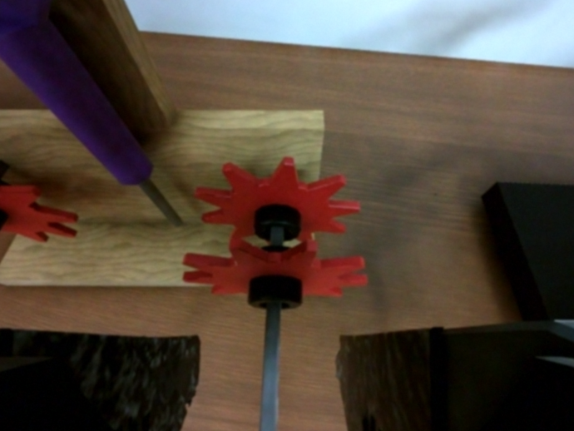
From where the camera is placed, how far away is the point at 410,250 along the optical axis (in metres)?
0.202

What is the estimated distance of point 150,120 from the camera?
0.121 m

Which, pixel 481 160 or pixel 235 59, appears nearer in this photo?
pixel 481 160

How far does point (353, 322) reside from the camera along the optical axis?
0.179 m

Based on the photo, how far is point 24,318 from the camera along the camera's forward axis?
189 millimetres

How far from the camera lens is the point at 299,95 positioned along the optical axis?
0.966 ft

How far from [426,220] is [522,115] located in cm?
18.0

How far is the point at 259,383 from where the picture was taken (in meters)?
0.164

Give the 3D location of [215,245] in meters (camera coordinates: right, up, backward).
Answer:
(-0.051, -0.022, -0.196)

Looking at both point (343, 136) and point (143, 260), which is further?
point (343, 136)

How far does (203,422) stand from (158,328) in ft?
0.207

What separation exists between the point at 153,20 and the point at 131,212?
30.3 centimetres

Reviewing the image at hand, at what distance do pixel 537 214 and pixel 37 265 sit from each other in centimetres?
35.5

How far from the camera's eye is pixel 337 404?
157 millimetres

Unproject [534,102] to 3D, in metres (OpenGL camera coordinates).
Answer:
(0.267, 0.121, -0.278)

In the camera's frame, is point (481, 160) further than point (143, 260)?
Yes

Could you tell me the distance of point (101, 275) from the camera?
18.9 cm
